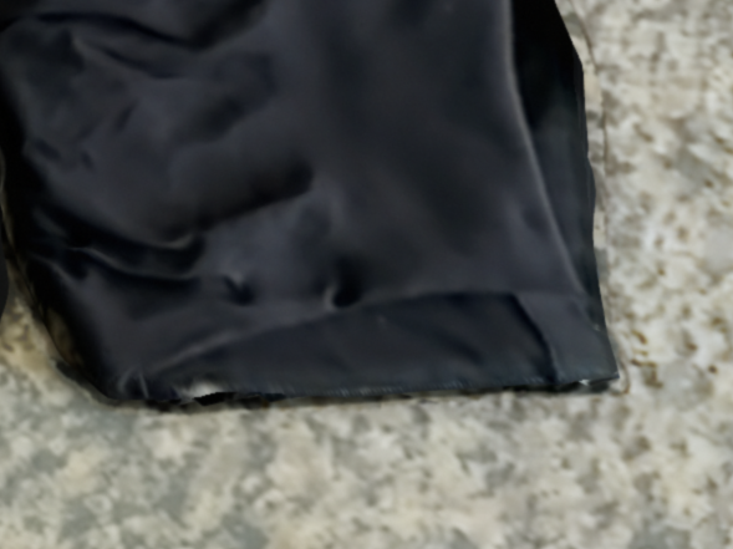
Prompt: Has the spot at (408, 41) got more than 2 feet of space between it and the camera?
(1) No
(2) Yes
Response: 2

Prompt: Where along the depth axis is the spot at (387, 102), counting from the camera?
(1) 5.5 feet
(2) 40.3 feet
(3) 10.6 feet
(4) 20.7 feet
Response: 1

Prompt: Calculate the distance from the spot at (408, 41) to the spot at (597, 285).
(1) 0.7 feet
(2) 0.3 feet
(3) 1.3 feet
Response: 2

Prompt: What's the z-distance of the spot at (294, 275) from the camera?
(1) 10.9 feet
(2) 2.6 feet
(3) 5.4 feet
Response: 3

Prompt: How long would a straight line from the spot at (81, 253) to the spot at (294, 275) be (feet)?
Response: 0.2 feet

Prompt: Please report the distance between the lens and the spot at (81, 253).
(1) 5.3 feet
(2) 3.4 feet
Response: 1

